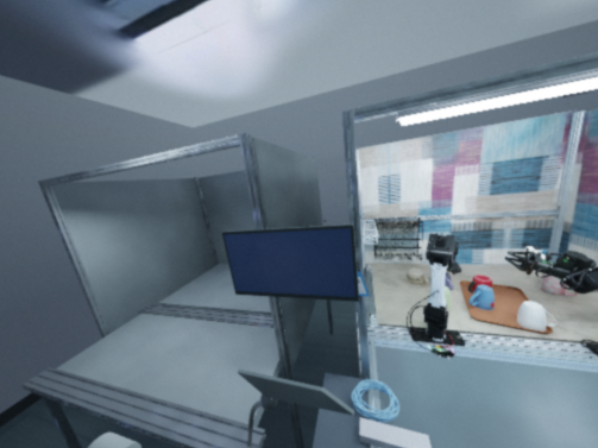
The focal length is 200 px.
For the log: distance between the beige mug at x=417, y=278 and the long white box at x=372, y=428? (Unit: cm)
90.8
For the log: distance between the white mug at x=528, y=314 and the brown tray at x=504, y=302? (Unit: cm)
20.5
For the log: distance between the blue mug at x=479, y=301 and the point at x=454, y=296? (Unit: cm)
13.0
